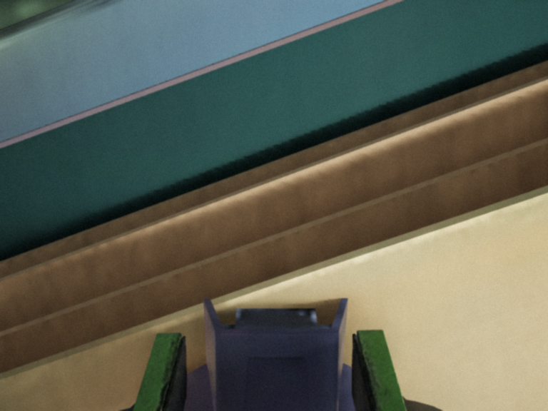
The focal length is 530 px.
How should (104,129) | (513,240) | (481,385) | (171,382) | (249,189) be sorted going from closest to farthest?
(171,382) → (513,240) → (481,385) → (249,189) → (104,129)

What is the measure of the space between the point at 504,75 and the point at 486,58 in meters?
0.011

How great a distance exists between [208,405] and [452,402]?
0.083 metres

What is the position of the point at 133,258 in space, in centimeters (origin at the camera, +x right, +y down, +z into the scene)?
(-5.9, 2.2, 22.3)

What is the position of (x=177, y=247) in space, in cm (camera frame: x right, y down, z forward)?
(-4.0, 1.7, 22.1)

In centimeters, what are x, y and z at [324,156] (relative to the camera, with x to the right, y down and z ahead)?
(2.2, -2.2, 23.5)

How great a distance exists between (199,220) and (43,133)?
8.2 cm

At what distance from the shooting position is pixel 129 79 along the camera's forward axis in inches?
8.74

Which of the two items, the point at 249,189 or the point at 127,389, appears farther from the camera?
the point at 249,189

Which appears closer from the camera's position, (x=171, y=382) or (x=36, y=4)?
(x=171, y=382)

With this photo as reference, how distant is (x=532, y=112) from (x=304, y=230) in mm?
100

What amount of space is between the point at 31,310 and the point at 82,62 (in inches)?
4.31

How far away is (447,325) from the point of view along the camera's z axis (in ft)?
0.546

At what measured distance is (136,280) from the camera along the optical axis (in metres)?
0.227

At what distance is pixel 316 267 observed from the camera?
159 mm

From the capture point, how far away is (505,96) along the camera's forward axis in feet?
0.653

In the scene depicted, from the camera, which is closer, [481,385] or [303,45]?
[481,385]

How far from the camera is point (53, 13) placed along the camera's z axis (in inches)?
8.32

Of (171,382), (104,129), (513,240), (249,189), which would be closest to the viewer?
(171,382)

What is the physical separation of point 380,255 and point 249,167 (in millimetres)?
100

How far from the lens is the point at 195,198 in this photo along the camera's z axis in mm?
242

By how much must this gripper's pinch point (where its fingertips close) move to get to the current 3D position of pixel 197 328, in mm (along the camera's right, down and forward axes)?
(-23, -7, 9)

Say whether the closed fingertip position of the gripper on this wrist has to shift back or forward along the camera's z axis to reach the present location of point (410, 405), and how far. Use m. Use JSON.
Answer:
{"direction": "back", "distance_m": 0.031}

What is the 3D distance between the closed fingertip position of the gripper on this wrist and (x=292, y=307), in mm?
17

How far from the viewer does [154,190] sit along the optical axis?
24.5 cm

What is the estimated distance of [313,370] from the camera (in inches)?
5.78

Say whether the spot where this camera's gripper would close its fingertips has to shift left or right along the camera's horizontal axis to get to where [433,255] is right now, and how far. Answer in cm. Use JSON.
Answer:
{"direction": "right", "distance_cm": 4.9}
